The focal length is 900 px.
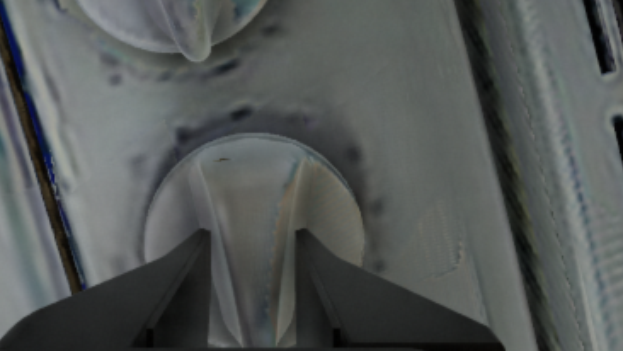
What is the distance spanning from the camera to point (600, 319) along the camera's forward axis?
9.25 inches

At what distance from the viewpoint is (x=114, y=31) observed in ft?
0.635

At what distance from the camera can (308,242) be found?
0.177 m

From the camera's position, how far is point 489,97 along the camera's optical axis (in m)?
0.241

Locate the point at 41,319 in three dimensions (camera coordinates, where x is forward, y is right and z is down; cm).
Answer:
(12.5, -3.8, 2.0)

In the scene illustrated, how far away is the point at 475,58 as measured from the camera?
0.792ft

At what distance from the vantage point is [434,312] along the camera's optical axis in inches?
5.16

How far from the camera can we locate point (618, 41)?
23.7cm

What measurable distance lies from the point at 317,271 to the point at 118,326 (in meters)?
0.042

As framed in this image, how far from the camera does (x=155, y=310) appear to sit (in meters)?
0.131

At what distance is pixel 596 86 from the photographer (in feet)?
0.764

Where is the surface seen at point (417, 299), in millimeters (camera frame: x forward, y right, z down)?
(138, 16, 19)

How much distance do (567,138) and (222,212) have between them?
0.096m

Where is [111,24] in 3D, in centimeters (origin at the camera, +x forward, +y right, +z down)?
(19.3, -4.4, -3.3)

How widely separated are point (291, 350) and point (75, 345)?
0.091ft
